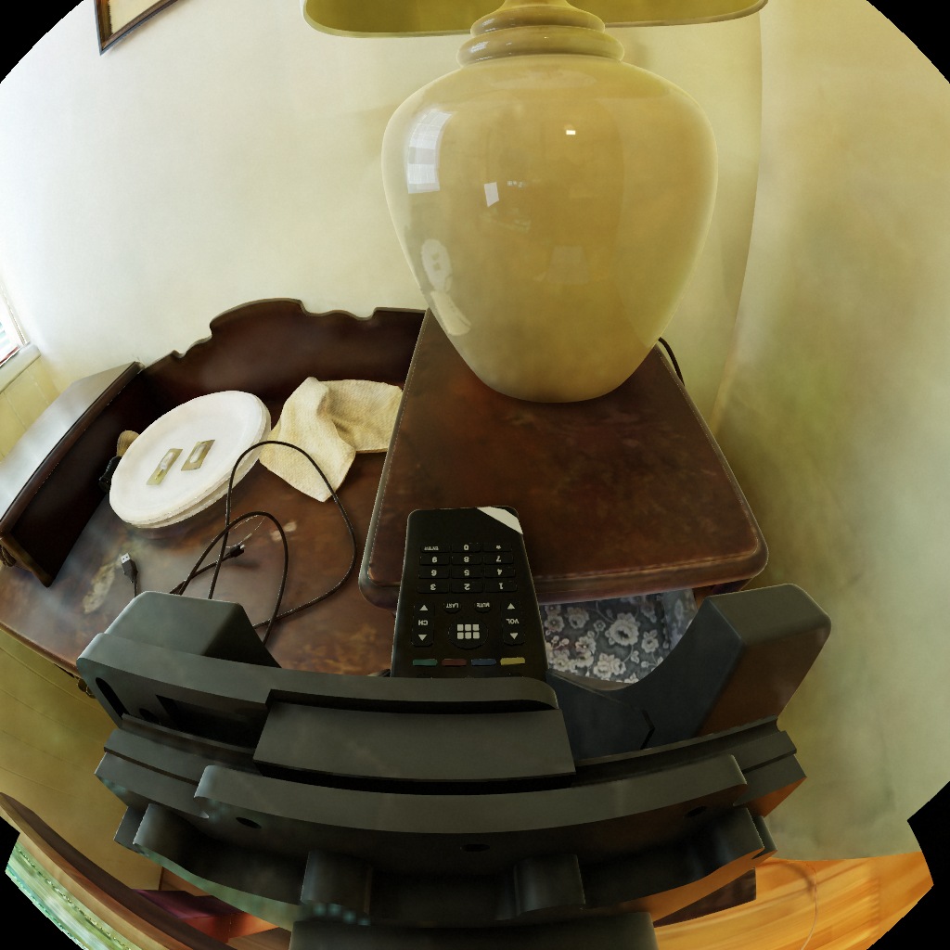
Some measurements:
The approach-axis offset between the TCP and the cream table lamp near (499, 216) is 10.4 centimeters.
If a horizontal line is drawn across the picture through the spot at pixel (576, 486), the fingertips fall below it.
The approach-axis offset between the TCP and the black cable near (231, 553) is 21.5 centimeters.
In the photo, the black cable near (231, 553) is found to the left of the gripper.
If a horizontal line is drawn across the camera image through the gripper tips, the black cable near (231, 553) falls above it.
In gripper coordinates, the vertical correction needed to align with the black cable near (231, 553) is 8.6 centimeters down.
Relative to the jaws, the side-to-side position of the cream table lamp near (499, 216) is 2.0 centimeters to the right.
